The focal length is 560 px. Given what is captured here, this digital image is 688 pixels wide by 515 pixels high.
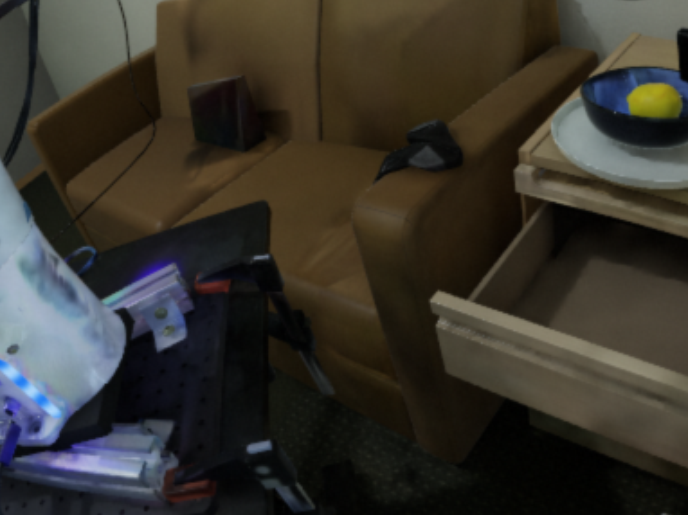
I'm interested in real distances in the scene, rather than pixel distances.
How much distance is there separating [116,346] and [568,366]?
0.453 m

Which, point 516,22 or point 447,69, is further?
point 447,69

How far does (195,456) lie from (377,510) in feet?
2.602

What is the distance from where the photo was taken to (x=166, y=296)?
1.876ft

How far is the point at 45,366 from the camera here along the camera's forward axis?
0.421m

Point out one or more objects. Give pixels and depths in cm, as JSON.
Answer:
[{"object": "dark wedge-shaped block", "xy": [233, 105], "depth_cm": 151.2}, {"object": "dark grey socks", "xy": [433, 135], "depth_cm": 83.6}]

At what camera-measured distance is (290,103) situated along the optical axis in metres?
1.557

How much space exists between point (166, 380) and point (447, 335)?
325 mm

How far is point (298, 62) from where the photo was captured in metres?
1.480

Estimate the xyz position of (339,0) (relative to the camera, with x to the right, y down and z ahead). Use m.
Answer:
(-0.034, -0.648, 1.330)

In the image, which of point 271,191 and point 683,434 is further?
point 271,191

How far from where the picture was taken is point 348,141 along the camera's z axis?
4.793 feet

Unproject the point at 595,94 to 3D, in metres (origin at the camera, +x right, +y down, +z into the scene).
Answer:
(0.337, -0.234, 0.700)

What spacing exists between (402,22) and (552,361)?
0.928 meters

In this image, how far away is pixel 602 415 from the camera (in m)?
0.551

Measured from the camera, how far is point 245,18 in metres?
1.585

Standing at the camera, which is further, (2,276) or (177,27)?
(177,27)

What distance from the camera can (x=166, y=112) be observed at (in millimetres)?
2059
